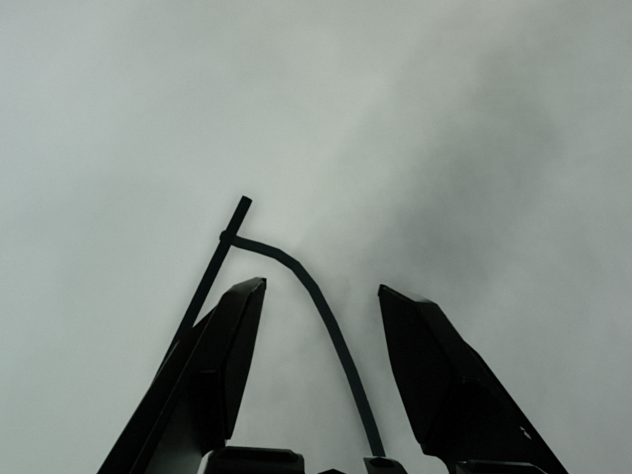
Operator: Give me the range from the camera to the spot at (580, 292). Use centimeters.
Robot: Close to 13.1 cm.
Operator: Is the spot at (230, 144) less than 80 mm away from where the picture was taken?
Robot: no
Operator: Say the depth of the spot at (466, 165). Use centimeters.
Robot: I'd estimate 13.9 cm.
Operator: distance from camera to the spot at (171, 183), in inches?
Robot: Maybe 5.2 in.
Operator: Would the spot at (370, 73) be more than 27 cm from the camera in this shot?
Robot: no
